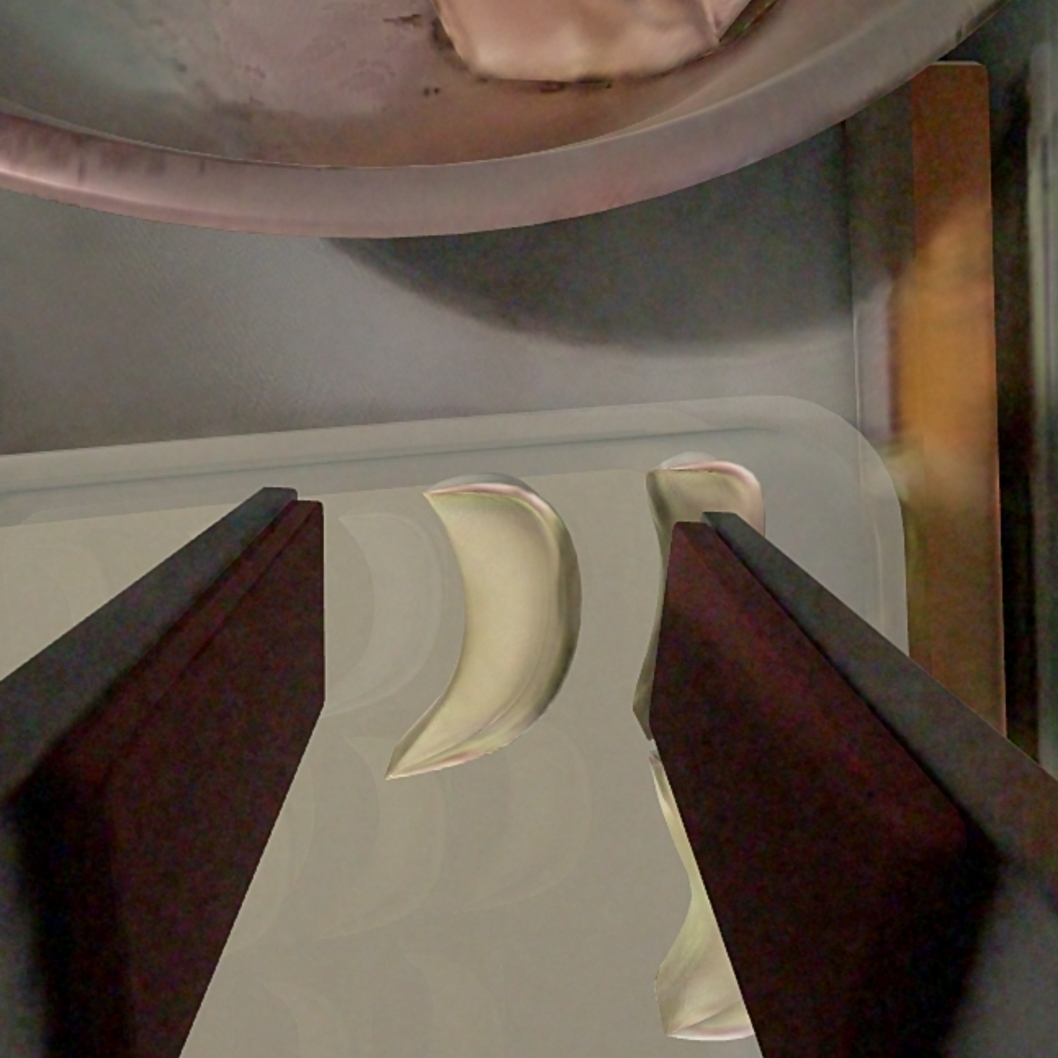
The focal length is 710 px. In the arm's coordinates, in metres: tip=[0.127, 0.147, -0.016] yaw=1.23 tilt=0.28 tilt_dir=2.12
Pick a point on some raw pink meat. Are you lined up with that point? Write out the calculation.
Raw pink meat: pixel (594, 10)
Going straight down, the gripper lands at: (420, 520)
Gap right in the image ~ 0.037 m
Gap up in the image ~ 0.125 m
Image right, in the arm's axes = (cos(yaw), sin(yaw)) = (cos(1.23), sin(1.23)) = (0.334, 0.942)
Image up, in the arm's axes = (-sin(yaw), cos(yaw)) = (-0.942, 0.334)
Move = gap right * image right + gap up * image up = 0.037 * (0.334, 0.942) + 0.125 * (-0.942, 0.334) = (-0.105, 0.077) m
Target = tip + move = (0.127, 0.147) + (-0.105, 0.077) = (0.022, 0.224) m
Length of the move = sqrt((-0.105)**2 + 0.077**2) = 0.130 m
Lined up (within 0.02 m)? 0.130 >= 0.02, so no
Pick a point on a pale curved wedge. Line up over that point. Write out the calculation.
Pale curved wedge: pixel (493, 527)
Going straight down, the gripper lands at: (420, 520)
Gap right in the image ~ 0.012 m
Gap up in the image ~ 0.001 m
Image right, in the arm's axes = (cos(yaw), sin(yaw)) = (cos(1.23), sin(1.23)) = (0.334, 0.942)
Image up, in the arm's axes = (-sin(yaw), cos(yaw)) = (-0.942, 0.334)
Move = gap right * image right + gap up * image up = 0.012 * (0.334, 0.942) + 0.001 * (-0.942, 0.334) = (0.003, 0.012) m
Target = tip + move = (0.127, 0.147) + (0.003, 0.012) = (0.130, 0.159) m
Length of the move = sqrt(0.003**2 + 0.012**2) = 0.012 m
Lined up before moving (within 0.02 m)? 0.012 < 0.02, so yes
